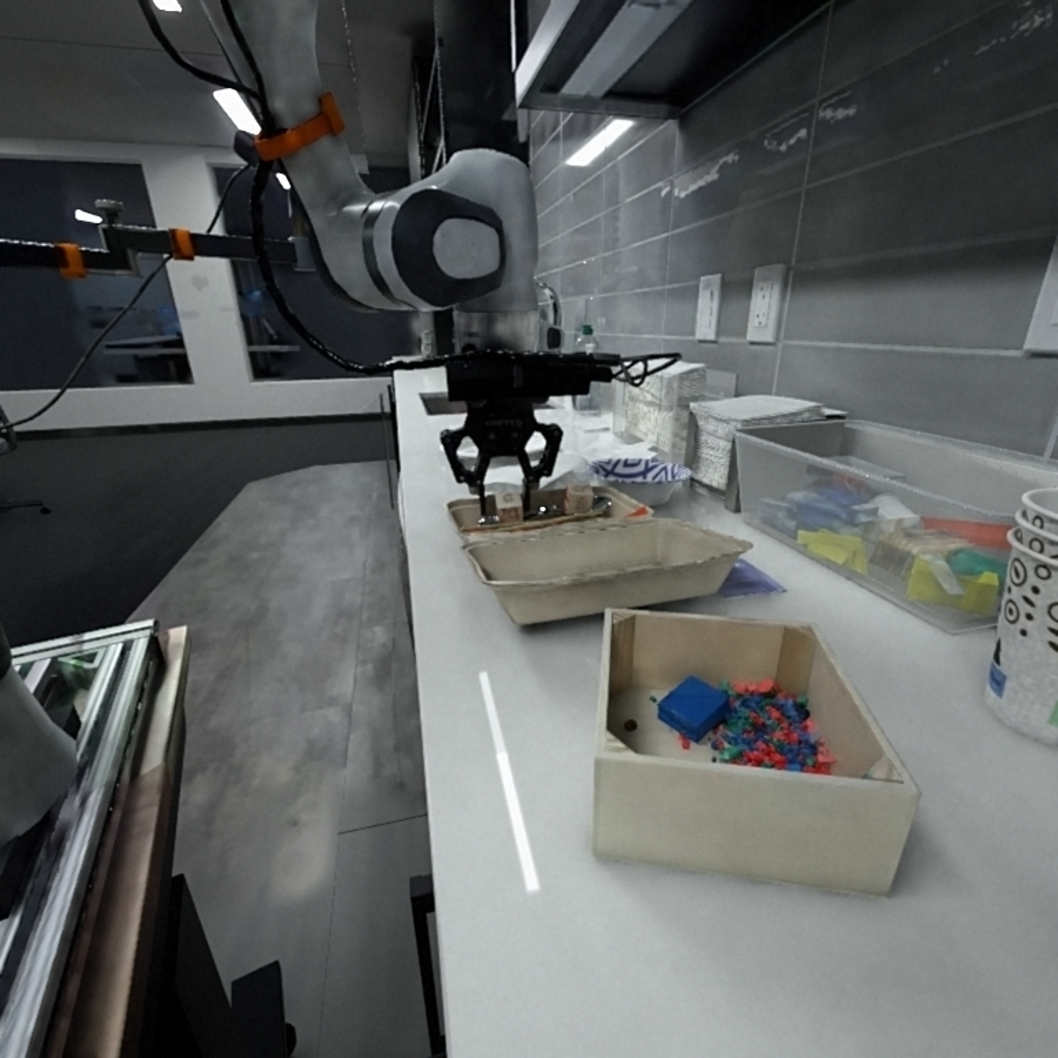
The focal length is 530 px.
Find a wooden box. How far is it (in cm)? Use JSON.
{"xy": [633, 783], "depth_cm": 23.5}
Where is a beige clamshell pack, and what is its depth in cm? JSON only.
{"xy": [646, 555], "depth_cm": 56.2}
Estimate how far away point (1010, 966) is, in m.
0.211
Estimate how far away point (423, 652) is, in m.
0.419
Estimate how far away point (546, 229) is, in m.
1.969
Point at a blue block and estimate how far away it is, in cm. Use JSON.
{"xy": [689, 699], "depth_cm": 33.0}
